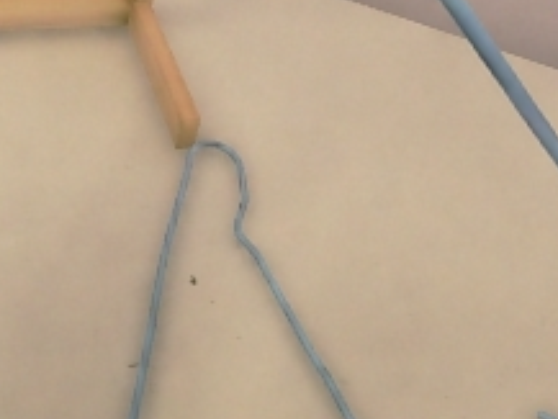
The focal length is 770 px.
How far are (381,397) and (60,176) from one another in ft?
0.698

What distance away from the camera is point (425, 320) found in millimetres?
434

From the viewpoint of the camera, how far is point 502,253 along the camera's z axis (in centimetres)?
48.4

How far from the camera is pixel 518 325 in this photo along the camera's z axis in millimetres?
448

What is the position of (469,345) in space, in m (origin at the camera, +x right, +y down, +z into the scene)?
(0.097, 0.071, 0.429)

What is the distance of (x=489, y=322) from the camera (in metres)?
0.444

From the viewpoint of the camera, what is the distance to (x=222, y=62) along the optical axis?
1.799 feet

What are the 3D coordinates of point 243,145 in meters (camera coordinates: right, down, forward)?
(-0.025, -0.041, 0.494)

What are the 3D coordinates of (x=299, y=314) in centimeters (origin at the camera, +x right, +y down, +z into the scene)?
(0.9, 5.5, 41.4)

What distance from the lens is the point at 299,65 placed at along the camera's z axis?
568 mm

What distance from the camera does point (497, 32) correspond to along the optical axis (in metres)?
0.642

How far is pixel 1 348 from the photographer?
0.353 m

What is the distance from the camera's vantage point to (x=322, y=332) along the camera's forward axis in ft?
1.344
